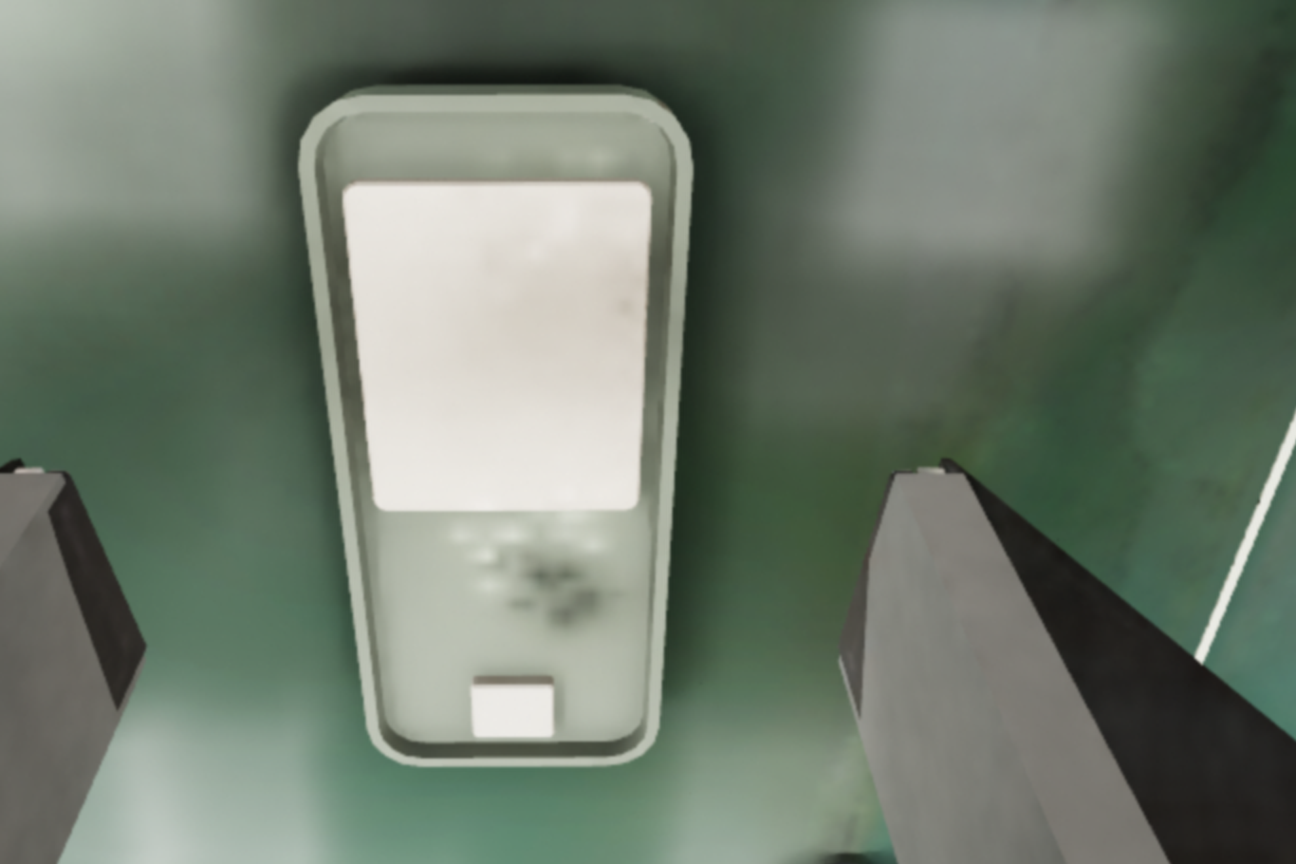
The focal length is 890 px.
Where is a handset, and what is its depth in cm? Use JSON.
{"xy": [544, 636], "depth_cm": 14.8}
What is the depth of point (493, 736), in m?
0.154
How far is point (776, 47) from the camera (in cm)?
11.9
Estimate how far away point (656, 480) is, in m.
0.134
